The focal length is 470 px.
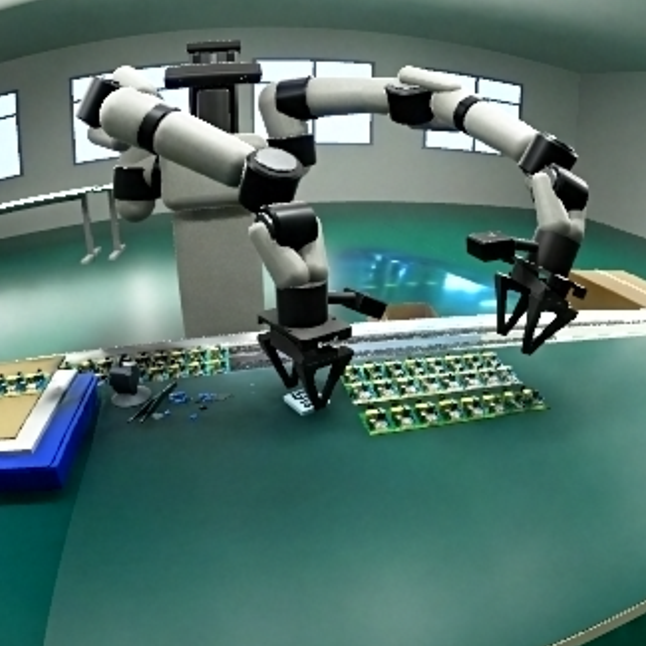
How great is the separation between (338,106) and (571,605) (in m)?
0.797

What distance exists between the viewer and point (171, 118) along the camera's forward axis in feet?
1.646

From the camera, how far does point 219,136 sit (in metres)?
0.503

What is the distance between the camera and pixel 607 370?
0.654 meters

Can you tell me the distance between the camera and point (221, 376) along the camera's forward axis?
25.11 inches

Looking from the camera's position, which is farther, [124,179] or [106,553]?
[124,179]

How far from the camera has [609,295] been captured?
1.720 m

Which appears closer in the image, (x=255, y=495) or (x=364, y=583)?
(x=364, y=583)

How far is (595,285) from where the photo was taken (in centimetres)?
179.8

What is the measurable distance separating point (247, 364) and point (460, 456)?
1.357 feet

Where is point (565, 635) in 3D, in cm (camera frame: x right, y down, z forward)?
(17.6, 22.1, 25.6)

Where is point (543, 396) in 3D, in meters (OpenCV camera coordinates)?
(0.296, 0.093, 0.582)

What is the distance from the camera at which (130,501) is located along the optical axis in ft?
1.319

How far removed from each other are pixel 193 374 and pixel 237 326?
29.1 cm

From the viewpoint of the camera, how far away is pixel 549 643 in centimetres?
25.2

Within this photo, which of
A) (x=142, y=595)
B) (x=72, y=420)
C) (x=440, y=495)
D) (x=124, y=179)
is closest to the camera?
(x=142, y=595)

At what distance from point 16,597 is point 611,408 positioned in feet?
2.319
